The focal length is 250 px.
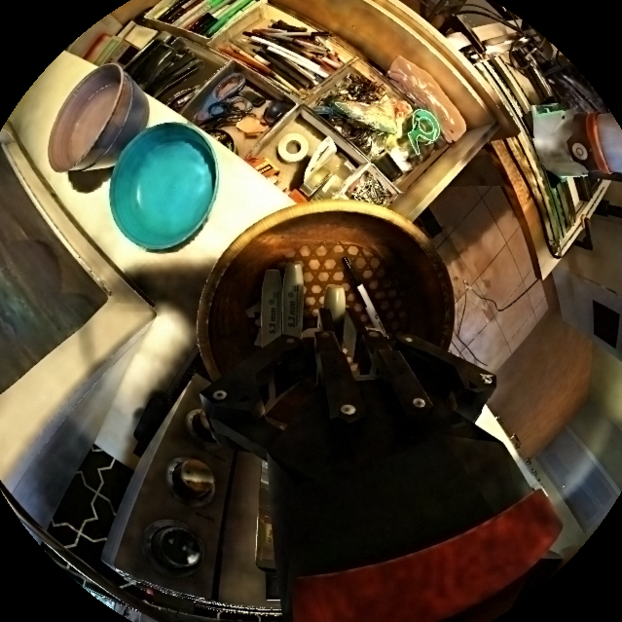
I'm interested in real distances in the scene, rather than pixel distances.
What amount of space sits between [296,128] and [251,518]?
52.9 cm

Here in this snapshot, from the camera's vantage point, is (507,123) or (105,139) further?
(507,123)

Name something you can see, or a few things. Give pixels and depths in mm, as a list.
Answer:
- teal bowl (153, 206): 201 mm

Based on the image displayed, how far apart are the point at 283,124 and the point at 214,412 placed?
422 mm

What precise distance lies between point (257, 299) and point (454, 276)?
1.35 meters

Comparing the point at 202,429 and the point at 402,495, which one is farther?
the point at 202,429

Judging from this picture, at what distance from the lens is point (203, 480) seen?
142 mm

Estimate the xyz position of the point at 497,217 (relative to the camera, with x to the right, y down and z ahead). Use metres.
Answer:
(1.129, -0.564, 1.123)

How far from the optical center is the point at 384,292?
0.25 m

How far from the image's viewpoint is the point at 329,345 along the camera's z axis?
0.386 ft

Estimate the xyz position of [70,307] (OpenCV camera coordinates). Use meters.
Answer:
(-0.187, -0.003, 0.128)

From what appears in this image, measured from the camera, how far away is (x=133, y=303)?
202 mm

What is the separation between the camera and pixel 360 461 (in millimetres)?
61

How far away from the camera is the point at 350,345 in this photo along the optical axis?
152mm

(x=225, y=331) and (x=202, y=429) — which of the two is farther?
(x=225, y=331)

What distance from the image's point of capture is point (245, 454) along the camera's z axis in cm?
21.1

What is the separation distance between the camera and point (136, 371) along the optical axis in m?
0.28

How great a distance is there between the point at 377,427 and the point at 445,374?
54 mm
